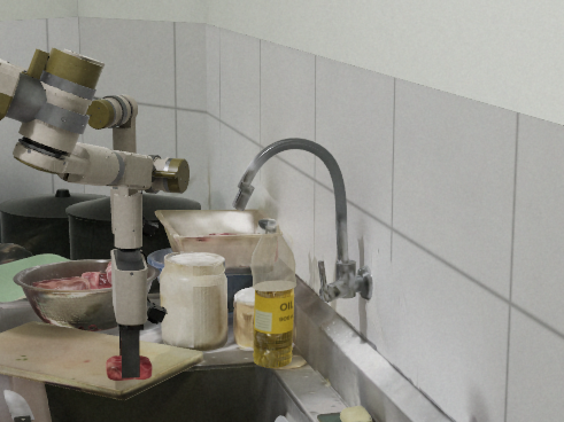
### How wide is the yellow oil bottle at [276, 309] from the gripper's point of view in cm? Answer in JSON.
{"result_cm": 6}

### What length does the yellow oil bottle at [276, 309] have in cm? Answer in JSON.
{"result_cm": 23}

### How far is the cream cutting board from where the picture was taken in cm? Answer in JSON.
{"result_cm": 213}

